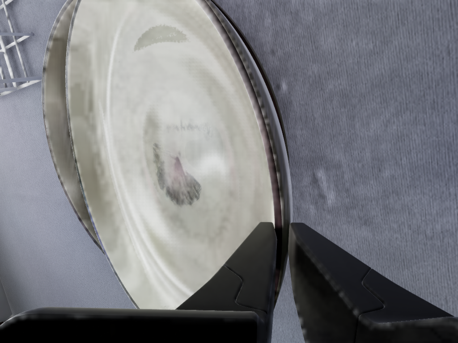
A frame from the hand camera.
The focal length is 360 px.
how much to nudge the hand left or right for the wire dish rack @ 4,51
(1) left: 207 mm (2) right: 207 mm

(1) left: 207 mm

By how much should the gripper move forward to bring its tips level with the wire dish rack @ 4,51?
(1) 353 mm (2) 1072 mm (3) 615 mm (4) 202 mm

(4) 202 mm

